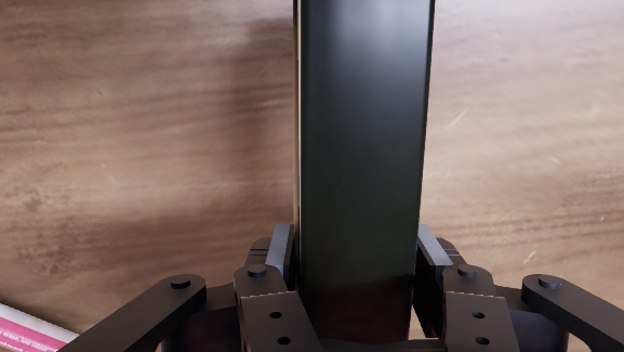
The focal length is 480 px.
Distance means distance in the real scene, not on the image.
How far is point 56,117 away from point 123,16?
6.0 centimetres

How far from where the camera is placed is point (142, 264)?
10.15 inches

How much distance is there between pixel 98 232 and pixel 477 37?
21.5 centimetres

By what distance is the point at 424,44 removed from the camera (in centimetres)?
10.3

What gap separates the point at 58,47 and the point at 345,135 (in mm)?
181

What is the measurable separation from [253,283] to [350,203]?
0.03 meters

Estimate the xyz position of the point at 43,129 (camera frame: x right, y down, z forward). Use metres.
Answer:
(-0.132, -0.023, 0.237)

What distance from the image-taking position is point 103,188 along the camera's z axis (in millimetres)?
246

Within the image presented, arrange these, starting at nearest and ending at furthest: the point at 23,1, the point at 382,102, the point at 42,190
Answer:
the point at 382,102
the point at 23,1
the point at 42,190

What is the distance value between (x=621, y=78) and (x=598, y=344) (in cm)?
18.7

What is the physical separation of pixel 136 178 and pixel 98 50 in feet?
0.21

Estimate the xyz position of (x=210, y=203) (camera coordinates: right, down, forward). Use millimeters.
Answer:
(-53, 14, 249)

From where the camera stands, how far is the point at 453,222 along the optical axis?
25.5 centimetres

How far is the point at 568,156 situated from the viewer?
0.25 meters

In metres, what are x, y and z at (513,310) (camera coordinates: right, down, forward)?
(0.048, 0.032, 0.115)

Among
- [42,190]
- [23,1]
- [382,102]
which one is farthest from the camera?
[42,190]

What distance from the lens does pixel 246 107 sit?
23.6 cm

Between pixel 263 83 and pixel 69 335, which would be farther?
pixel 69 335

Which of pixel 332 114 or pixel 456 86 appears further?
pixel 456 86

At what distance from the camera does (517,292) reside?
12.3cm

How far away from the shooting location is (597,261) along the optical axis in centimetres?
26.4

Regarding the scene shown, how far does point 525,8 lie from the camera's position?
0.23m

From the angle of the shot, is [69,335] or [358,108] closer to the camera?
[358,108]
